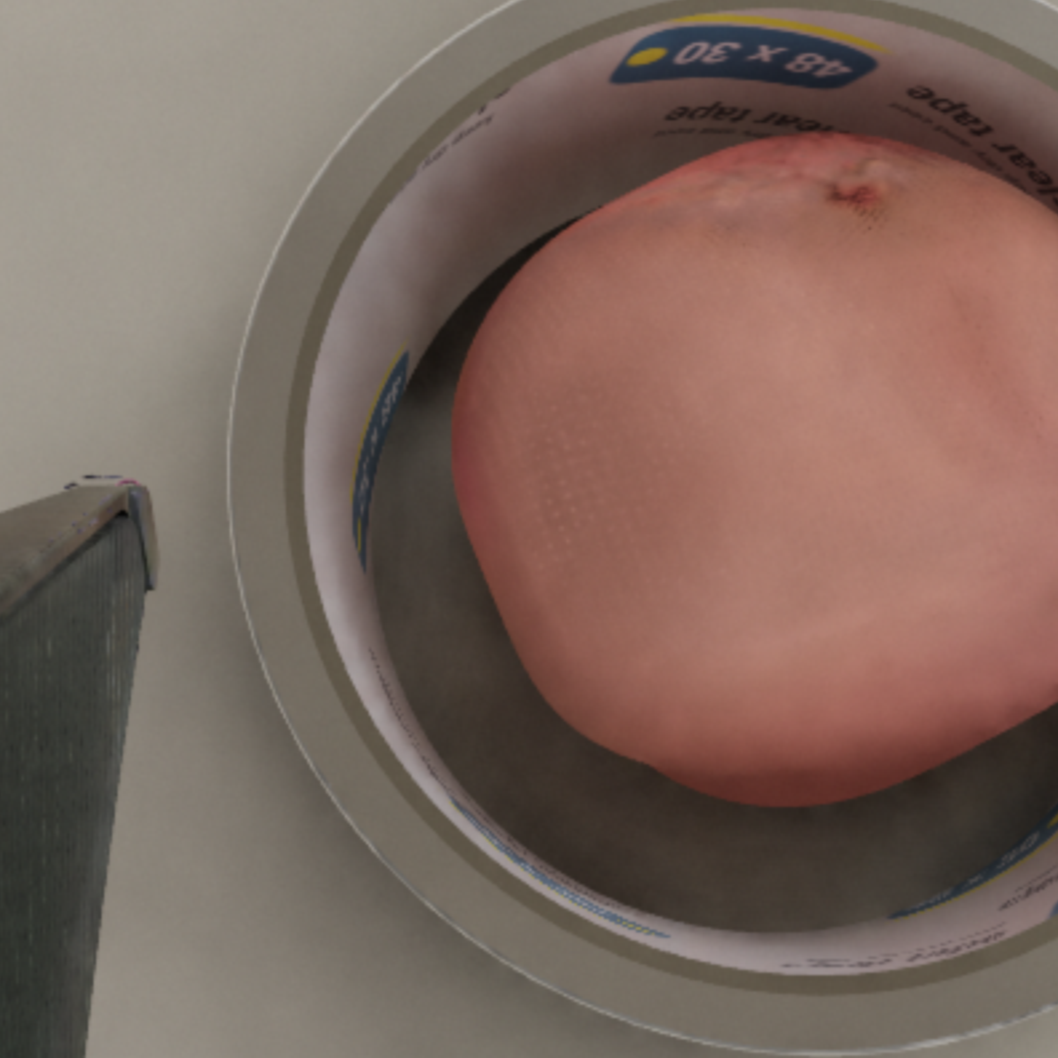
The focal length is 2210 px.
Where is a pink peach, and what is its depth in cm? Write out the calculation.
Position in the image: (853, 586)
Opposite edges: (675, 171), (965, 750)
Apparent span = sqrt((965 - 675)**2 + (750 - 171)**2) = 648 px
Physical span ~ 5.0 cm
Distance from the camera = focal length * physical span / apparent span = 2210 * 5.0 / 648 = 17.1 cm
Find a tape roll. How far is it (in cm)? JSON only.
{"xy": [1021, 931], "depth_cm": 16.4}
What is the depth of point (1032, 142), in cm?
18.1
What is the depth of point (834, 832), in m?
0.212
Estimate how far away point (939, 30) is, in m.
0.169
